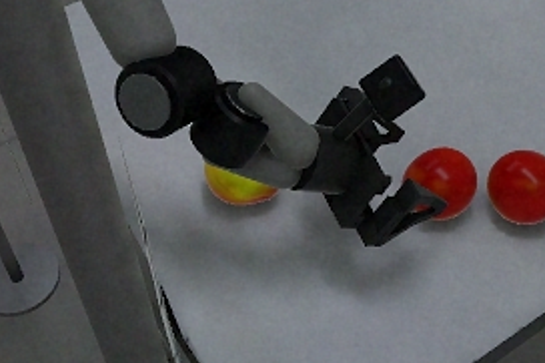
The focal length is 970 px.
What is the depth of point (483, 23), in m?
1.120
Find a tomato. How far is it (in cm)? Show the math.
Pixel: (529, 187)
Edge pixels: (524, 150), (524, 224)
Apparent size = 224 - 150 = 74 px
Physical size: about 6.9 cm
Depth = focal length * physical size / apparent size = 970 * 6.9 / 74 = 90.4 cm
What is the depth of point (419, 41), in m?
1.095
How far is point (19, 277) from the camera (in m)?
1.675
